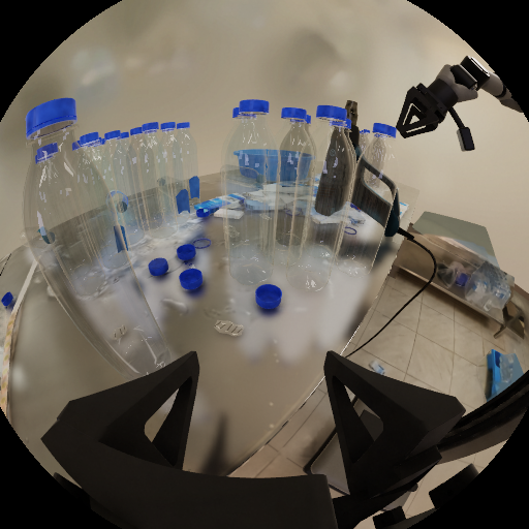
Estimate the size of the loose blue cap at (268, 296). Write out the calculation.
Real size ≈ 3.0 cm
Endpoints: (255, 296), (282, 296)
Apparent size = 282 − 255 = 27 px
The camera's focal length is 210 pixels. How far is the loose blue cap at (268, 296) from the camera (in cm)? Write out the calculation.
Distance from the camera = focal length × real size / apparent size = 210 × 3.0 / 27 = 23.3 cm
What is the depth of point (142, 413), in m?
0.044
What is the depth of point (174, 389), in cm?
6.9
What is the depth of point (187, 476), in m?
0.023
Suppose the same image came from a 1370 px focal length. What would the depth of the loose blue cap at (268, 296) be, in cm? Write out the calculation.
Distance from the camera = focal length × real size / apparent size = 1370 × 3.0 / 27 = 152.2 cm
